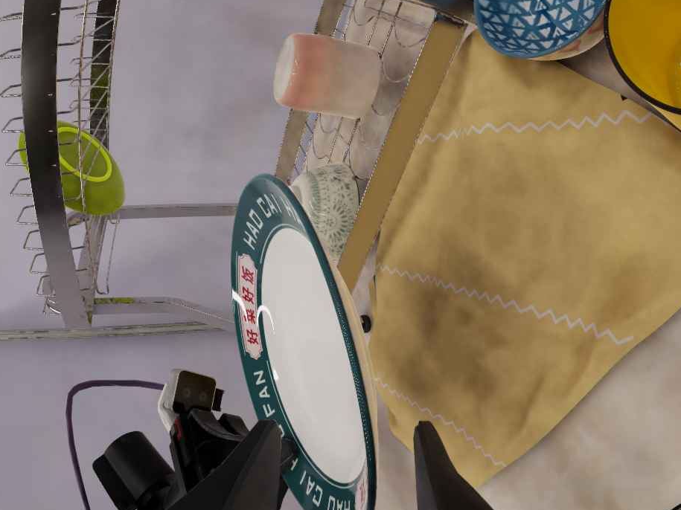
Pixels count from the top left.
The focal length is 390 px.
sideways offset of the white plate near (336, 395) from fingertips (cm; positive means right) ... -0.9
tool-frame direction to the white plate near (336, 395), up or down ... down
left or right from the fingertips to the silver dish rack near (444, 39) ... right
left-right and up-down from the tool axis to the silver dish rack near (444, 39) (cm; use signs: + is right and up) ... [+6.3, +21.1]
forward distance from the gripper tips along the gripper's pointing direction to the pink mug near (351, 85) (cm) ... 27.8
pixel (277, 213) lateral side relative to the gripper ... left
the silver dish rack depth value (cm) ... 26.4
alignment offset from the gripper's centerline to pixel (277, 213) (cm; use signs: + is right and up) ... [-3.8, +7.9]
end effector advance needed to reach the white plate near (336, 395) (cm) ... 6.0
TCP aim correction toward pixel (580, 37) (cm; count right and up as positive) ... [+12.7, +18.5]
